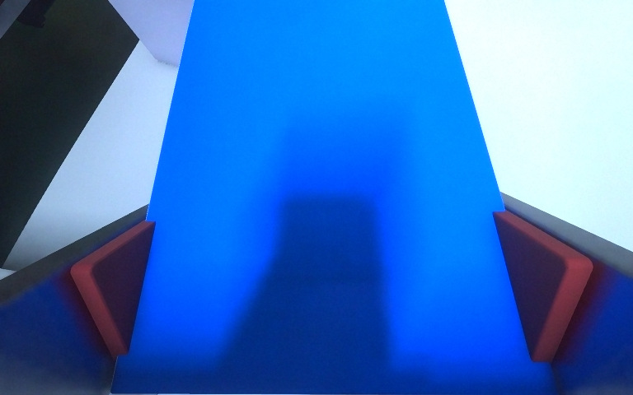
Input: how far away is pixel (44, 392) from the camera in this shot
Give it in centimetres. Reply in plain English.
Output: Measured from the camera, pixel (44, 392) is 3 centimetres away.
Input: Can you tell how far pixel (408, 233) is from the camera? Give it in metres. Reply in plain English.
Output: In this image, the depth of pixel (408, 233) is roughly 0.05 metres.
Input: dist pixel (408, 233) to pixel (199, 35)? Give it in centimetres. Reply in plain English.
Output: distance from pixel (408, 233) to pixel (199, 35) is roughly 7 centimetres
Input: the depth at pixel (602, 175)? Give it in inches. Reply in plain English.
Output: Pixel (602, 175) appears at a camera distance of 7 inches.
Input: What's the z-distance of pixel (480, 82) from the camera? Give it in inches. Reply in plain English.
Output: Seen from the camera, pixel (480, 82) lies at a depth of 8 inches.
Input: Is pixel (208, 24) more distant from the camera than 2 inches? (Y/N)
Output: Y.
